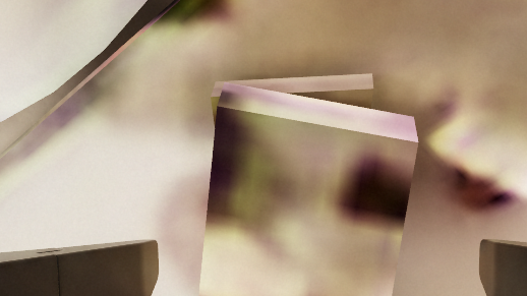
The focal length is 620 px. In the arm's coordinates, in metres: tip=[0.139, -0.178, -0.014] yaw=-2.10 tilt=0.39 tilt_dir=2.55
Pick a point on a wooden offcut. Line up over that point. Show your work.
Wooden offcut: pixel (287, 213)
Spot straight below the gripper: (320, 226)
Gap right in the picture ≈ -0.009 m
Gap up in the picture ≈ 0.005 m
Picture right, in the arm's axes = (cos(yaw), sin(yaw)) = (cos(-2.10), sin(-2.10)) = (-0.505, -0.863)
Picture up, in the arm's axes = (-sin(yaw), cos(yaw)) = (0.863, -0.505)
Move = gap right · picture right + gap up · picture up = -0.009 · (-0.505, -0.863) + 0.005 · (0.863, -0.505) = (0.009, 0.005) m
New position = tip + move = (0.139, -0.178) + (0.009, 0.005) = (0.148, -0.173) m
Distance to move = √(0.009² + 0.005²) = 0.010 m
Lined up already (within 0.02 m)? 0.010 < 0.02, so yes
